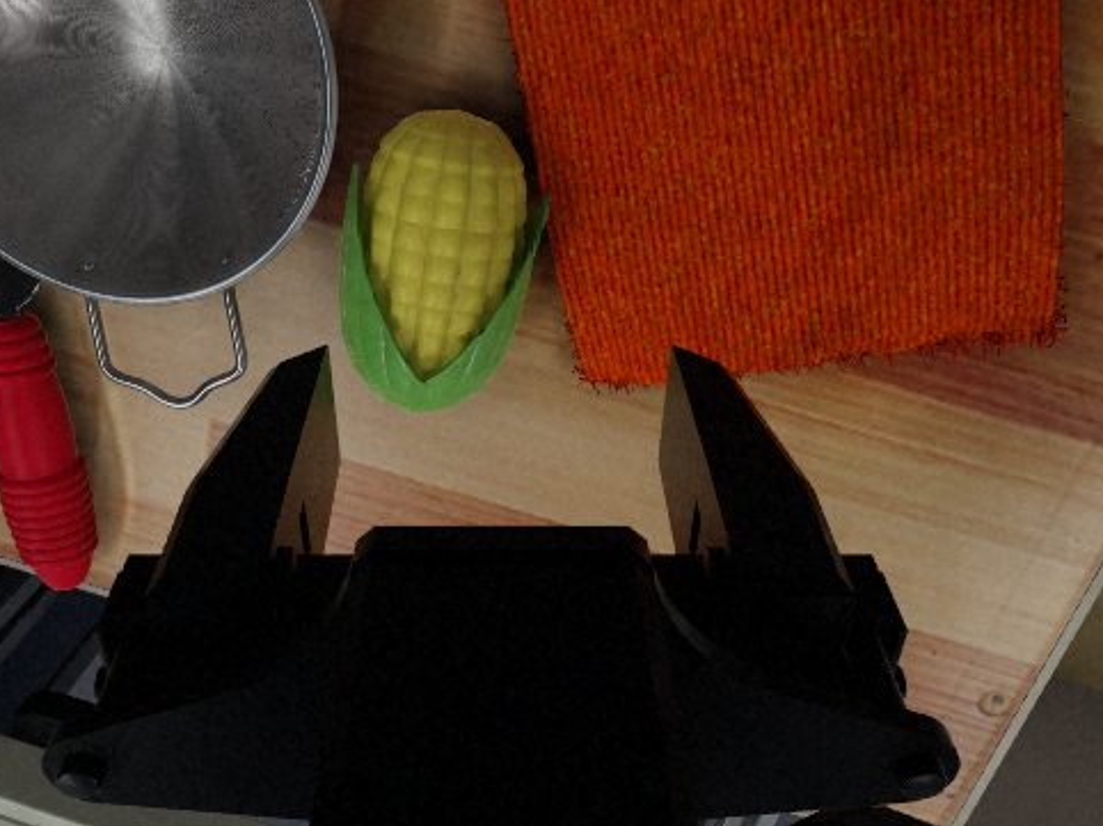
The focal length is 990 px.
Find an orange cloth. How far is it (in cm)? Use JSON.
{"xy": [824, 126], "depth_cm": 19.9}
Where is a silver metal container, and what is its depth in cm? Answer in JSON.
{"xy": [24, 72], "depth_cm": 22.5}
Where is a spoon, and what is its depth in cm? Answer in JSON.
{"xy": [62, 493], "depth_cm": 26.0}
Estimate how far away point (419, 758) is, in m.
0.075
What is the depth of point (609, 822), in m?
0.071
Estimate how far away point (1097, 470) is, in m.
0.229
